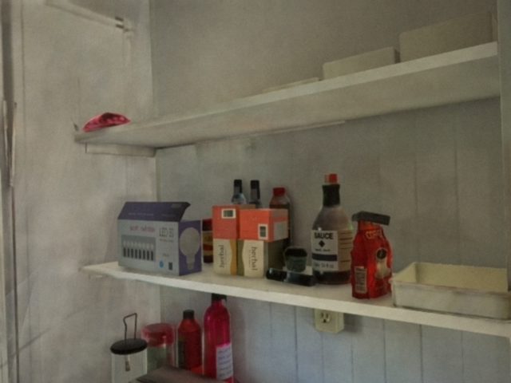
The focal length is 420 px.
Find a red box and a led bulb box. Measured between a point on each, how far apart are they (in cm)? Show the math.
Red box: at (276, 225), depth ≈ 97.6 cm
Led bulb box: at (178, 250), depth ≈ 100.8 cm
Difference across the image ≈ 24.4 cm
Depth difference = 100.8 − 97.6 = 3.2 cm
Total distance = √(difference across the image² + depth difference²) = √(24.4² + 3.2²) = 24.6 cm
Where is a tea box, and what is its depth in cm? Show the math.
Pixel: (224, 259)
Edges: (225, 238), (225, 274)
Span in the image = 274 − 238 = 36 px
Actual span ≈ 8.5 cm
Distance = focal length × actual span / span in the image = 420 × 8.5 / 36 = 99.2 cm
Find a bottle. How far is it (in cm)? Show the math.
Pixel: (330, 251)
Edges: (332, 173), (332, 284)
Span in the image = 284 − 173 = 111 px
Actual span ≈ 22.9 cm
Distance = focal length × actual span / span in the image = 420 × 22.9 / 111 = 86.6 cm
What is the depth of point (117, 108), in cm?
136.8
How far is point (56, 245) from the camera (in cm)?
118.9
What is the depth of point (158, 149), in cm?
146.1
